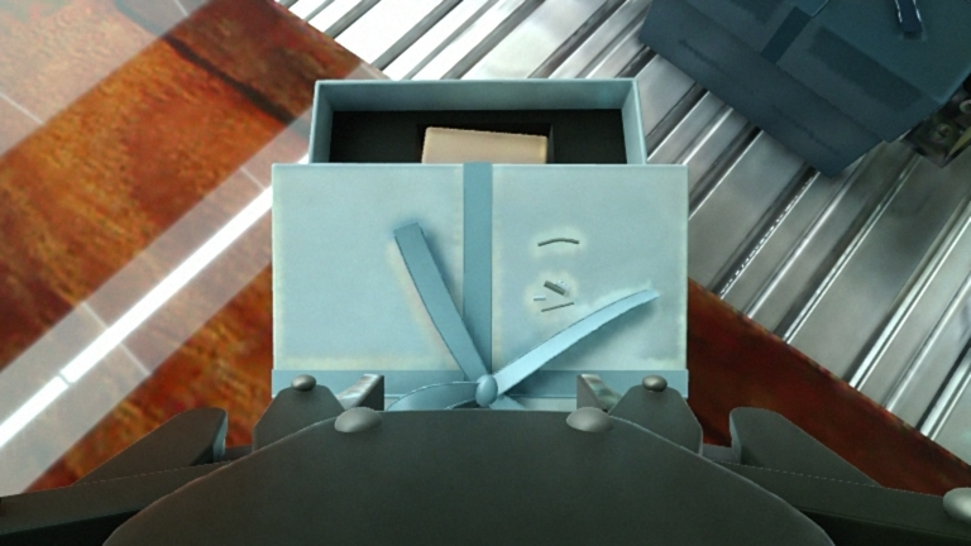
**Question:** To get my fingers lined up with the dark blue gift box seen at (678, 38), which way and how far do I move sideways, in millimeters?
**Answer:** I'd say 116 millimeters to the right.

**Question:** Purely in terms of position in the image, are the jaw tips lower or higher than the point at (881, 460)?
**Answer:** The jaw tips are higher in the image.

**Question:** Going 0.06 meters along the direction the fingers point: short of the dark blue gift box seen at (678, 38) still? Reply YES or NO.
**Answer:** YES.

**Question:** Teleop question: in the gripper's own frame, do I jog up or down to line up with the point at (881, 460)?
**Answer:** Move down.

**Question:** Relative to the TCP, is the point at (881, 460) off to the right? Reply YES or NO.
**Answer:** YES.

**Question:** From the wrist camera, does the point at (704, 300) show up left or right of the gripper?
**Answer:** Right for the point at (704, 300).

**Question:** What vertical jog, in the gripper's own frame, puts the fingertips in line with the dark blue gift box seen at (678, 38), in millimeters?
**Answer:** It's 175 millimeters up.

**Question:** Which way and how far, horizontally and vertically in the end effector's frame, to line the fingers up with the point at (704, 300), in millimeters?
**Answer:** The gripper should go 120 millimeters to the right and 22 millimeters up.

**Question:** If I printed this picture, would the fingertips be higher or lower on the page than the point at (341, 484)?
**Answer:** In the picture, the fingertips appear higher than the point at (341, 484).

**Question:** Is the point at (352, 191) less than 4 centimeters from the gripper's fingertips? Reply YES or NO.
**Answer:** NO.

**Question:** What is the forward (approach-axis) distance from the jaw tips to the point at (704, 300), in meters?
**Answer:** Close to 0.109 meters.

